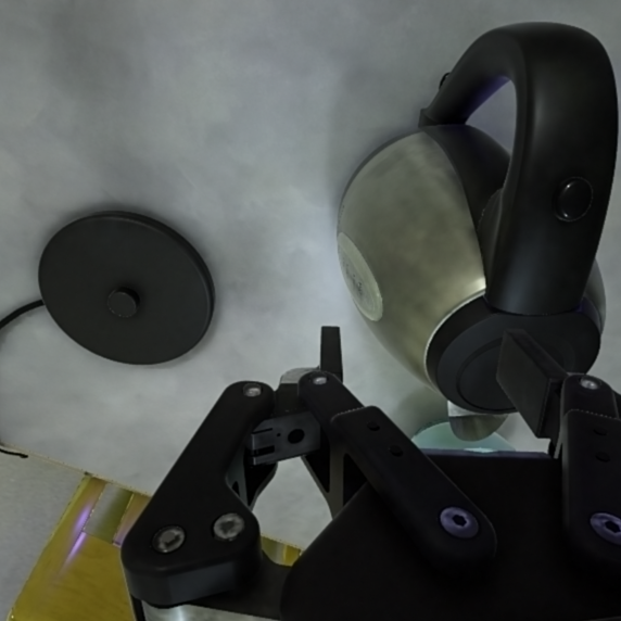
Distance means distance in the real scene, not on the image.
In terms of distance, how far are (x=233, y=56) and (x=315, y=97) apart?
66 mm

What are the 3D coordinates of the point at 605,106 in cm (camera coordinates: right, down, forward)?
(11.1, -7.7, 16.3)

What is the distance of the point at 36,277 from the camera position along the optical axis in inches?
16.26

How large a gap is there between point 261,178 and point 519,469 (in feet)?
1.058

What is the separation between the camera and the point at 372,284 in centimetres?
25.7

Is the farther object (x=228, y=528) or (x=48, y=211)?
(x=48, y=211)

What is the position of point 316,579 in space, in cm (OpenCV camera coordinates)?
(0.1, 4.3, 7.1)

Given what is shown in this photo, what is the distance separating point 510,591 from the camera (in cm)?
6.9

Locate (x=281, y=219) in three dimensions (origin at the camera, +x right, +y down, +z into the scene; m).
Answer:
(-0.026, -0.081, 0.386)

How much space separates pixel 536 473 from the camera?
92 mm

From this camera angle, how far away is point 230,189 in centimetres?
37.2

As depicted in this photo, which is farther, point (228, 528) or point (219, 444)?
point (219, 444)

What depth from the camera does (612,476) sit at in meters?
0.082

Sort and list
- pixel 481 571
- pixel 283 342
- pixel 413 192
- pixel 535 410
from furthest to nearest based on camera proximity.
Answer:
pixel 283 342
pixel 413 192
pixel 535 410
pixel 481 571

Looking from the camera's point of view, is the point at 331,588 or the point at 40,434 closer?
the point at 331,588

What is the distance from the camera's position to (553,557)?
7.4 cm

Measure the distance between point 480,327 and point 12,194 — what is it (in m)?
0.390

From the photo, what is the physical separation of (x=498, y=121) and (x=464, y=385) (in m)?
0.235

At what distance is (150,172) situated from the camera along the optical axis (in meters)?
0.364

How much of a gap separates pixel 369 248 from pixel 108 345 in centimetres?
29.9

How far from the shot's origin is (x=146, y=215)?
1.257 ft

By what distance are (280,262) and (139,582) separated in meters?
0.347

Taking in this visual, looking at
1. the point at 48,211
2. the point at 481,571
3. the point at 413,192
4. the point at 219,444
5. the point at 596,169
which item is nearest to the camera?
the point at 481,571
